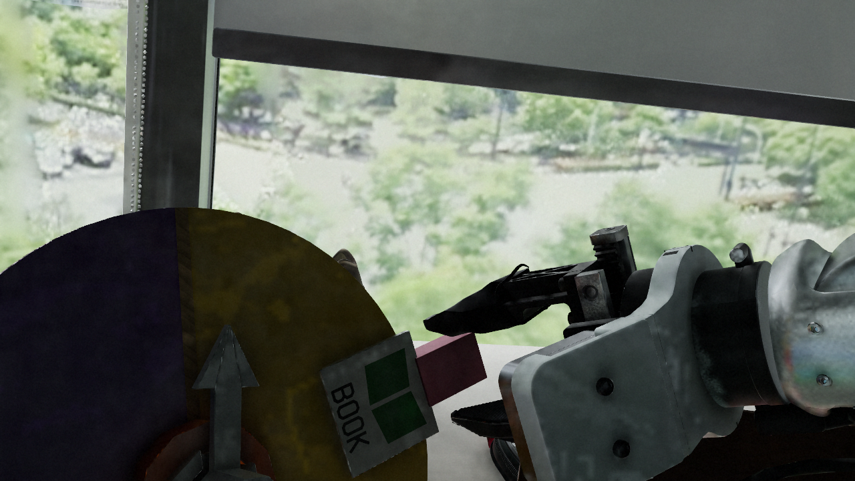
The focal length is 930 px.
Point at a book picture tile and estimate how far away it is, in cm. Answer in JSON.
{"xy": [364, 403], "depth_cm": 37.8}
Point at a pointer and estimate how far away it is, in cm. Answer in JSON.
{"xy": [226, 405], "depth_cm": 32.0}
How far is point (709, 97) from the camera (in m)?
1.049
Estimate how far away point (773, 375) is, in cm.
30.6
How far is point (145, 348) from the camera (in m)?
0.331
